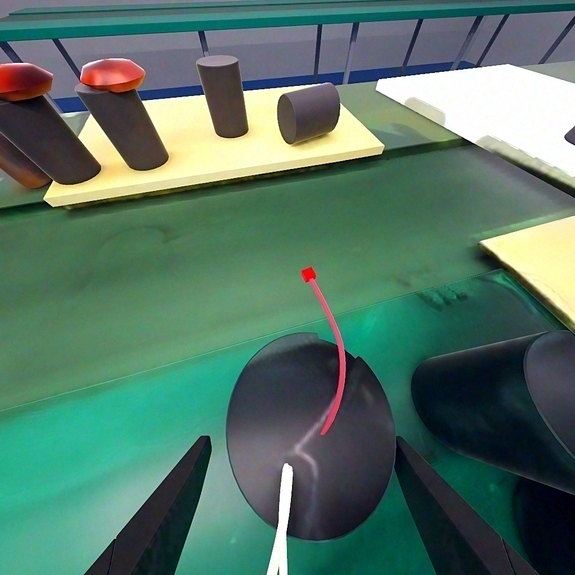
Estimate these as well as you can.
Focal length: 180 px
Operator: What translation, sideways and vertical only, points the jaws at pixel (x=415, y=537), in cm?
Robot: You'd go 8.5cm to the right and 11.1cm down.
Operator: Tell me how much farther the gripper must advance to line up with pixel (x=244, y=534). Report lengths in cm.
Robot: Around 1.3cm to go.
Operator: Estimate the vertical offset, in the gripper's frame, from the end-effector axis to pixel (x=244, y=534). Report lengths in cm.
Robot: It's 11.1cm down.
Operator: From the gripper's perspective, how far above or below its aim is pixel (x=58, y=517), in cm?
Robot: A correction of 10.5cm down.
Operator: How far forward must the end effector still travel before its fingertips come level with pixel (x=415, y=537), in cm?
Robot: 1.2cm along the approach axis.
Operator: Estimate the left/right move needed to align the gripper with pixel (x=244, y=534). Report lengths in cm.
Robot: About 3.7cm to the left, I think.
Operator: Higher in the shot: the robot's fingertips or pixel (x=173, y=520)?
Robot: The robot's fingertips are higher in the shot.
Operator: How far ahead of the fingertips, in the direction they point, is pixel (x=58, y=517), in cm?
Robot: 1.9cm forward.
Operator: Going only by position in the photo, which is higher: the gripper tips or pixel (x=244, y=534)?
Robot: The gripper tips are higher in the photo.
